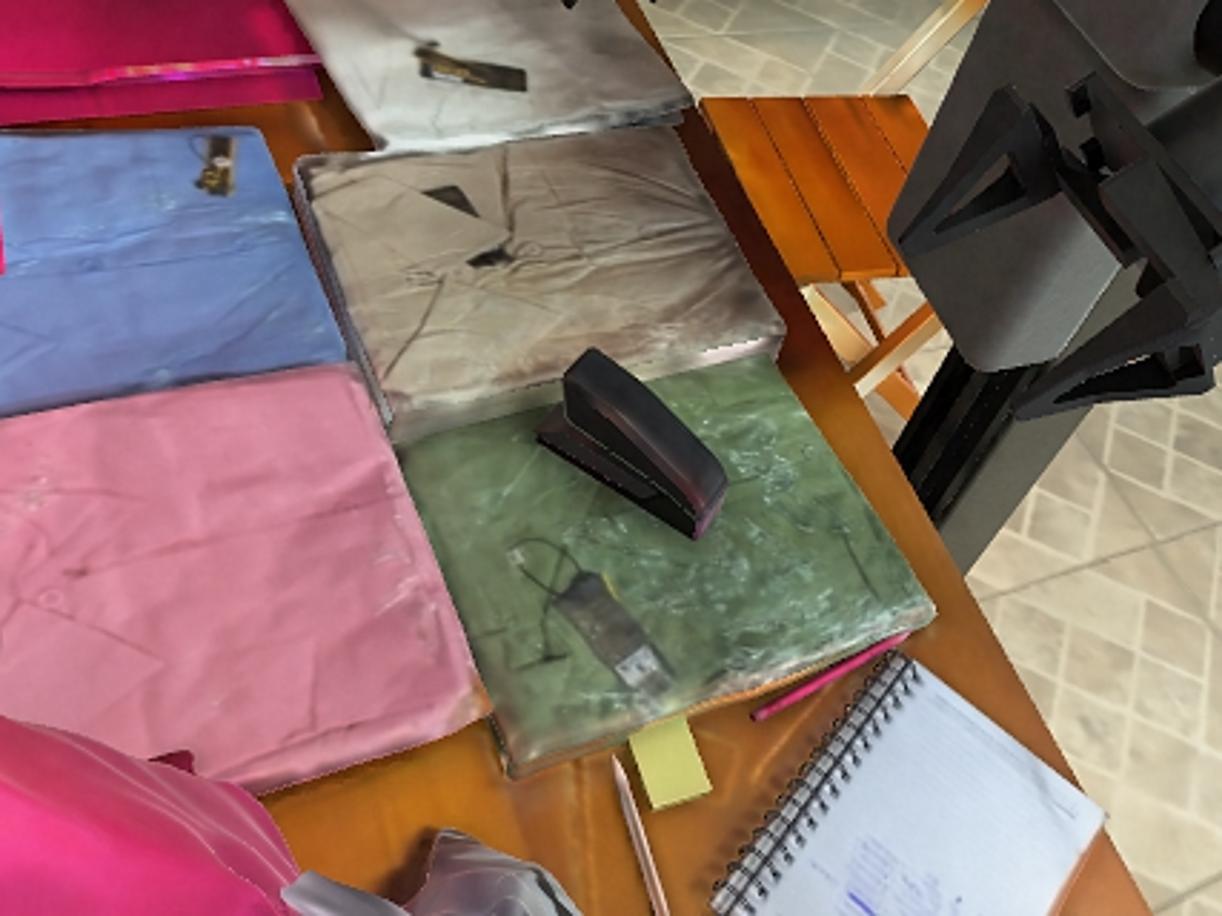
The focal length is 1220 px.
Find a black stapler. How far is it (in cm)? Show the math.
Pixel: (673, 462)
Edge pixels: (564, 394), (723, 494)
Apparent size = √((723 − 564)² + (494 − 394)²) = 188 px
Actual size ≈ 12.2 cm
Distance = focal length × actual size / apparent size = 1220 × 12.2 / 188 = 79.2 cm
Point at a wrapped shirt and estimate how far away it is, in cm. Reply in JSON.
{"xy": [453, 15], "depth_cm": 108.3}
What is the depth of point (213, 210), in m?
0.861
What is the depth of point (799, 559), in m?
0.817
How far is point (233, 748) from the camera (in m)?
0.624
